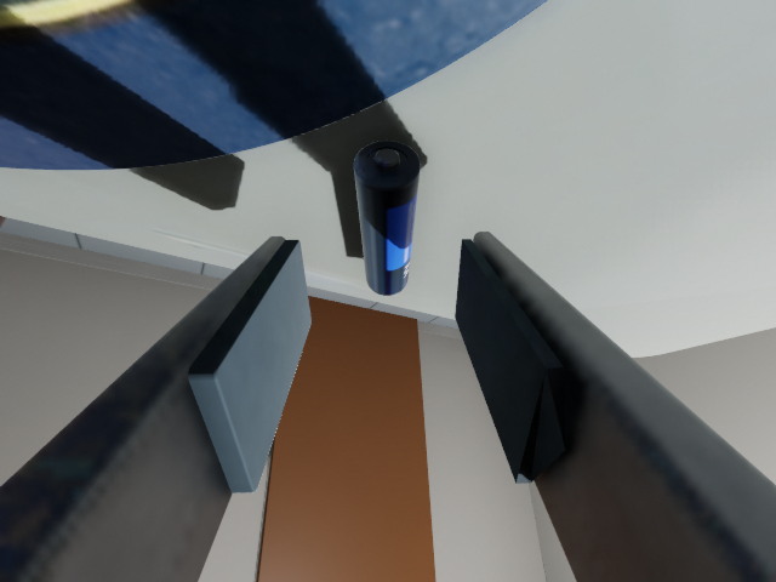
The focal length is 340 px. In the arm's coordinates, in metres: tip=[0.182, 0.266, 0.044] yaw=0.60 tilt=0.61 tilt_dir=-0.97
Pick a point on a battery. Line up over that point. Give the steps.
Battery: at (384, 247)
Going straight down, the gripper lands at: (380, 241)
Offset right in the picture ~ 0.001 m
Offset up in the picture ~ -0.003 m
Picture right, in the arm's axes = (cos(yaw), sin(yaw)) = (cos(0.60), sin(0.60)) = (0.825, 0.565)
Picture up, in the arm's axes = (-sin(yaw), cos(yaw)) = (-0.565, 0.825)
Move = offset right * picture right + offset up * picture up = 0.001 * (0.825, 0.565) + (-0.003) * (-0.565, 0.825) = (0.003, -0.002) m
Goal = tip + move = (0.182, 0.266) + (0.003, -0.002) = (0.185, 0.264) m
Distance to move = sqrt(0.003**2 + (-0.002)**2) = 0.004 m
Already lined up (within 0.02 m)? 0.004 < 0.02, so yes
